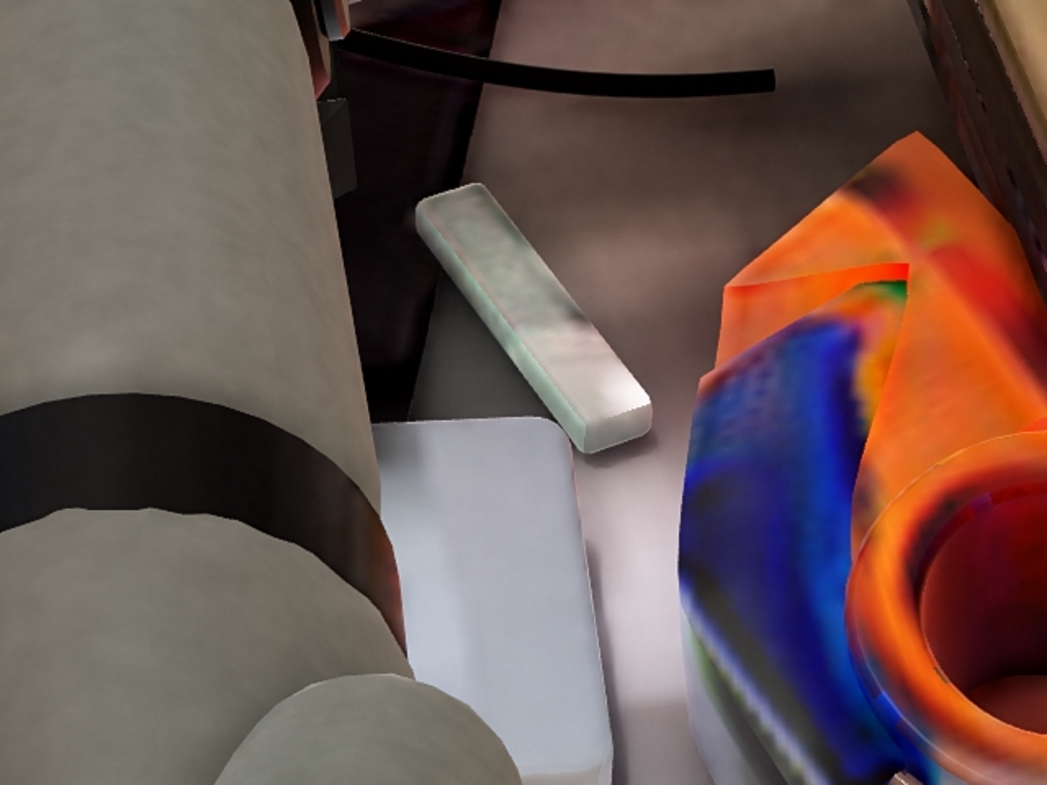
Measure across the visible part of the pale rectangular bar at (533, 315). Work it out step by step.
Physical size ≈ 1.9 cm
Endpoints: (499, 342), (567, 291)
Size in pixels = √((567 − 499)² + (342 − 291)²) = 85 px
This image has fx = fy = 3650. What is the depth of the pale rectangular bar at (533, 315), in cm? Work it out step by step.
Distance = focal length × physical size / size in pixels = 3650 × 1.9 / 85 = 81.6 cm
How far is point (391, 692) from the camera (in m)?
0.358
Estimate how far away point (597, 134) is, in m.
0.866
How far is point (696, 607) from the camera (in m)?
0.700
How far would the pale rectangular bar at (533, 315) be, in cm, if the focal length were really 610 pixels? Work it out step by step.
Distance = focal length × physical size / size in pixels = 610 × 1.9 / 85 = 13.6 cm
